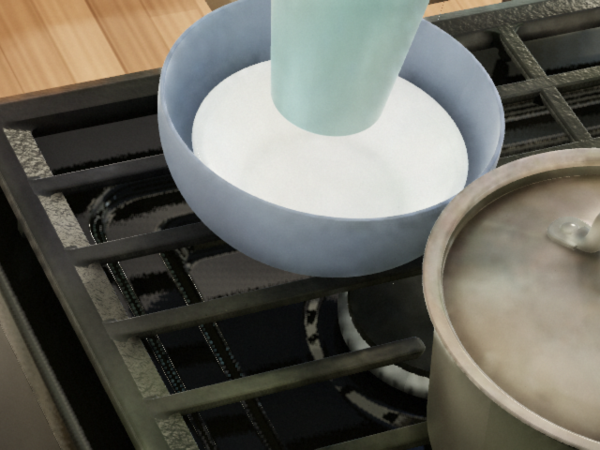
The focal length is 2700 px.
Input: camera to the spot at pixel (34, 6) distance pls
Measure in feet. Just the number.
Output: 9.5
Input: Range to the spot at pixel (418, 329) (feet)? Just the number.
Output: 4.4
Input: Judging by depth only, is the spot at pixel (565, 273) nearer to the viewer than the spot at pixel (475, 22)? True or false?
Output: True
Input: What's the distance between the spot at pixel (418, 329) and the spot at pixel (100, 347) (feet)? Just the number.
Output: 0.6
